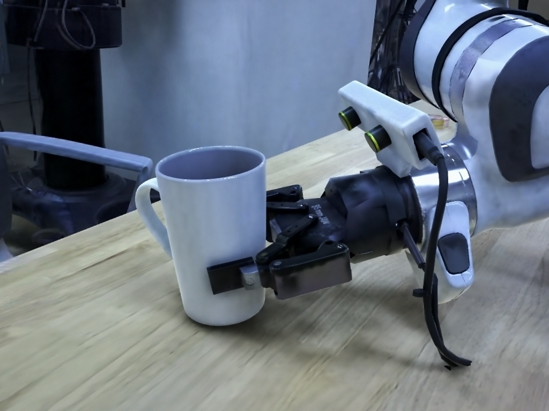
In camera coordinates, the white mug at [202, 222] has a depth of 39.3 cm.
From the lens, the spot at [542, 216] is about 46.4 cm away.
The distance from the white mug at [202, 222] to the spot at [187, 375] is 10.8 cm.
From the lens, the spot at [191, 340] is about 42.2 cm away.
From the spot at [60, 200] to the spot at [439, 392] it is 162.6 cm.
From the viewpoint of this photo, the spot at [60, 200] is 178.2 cm away.
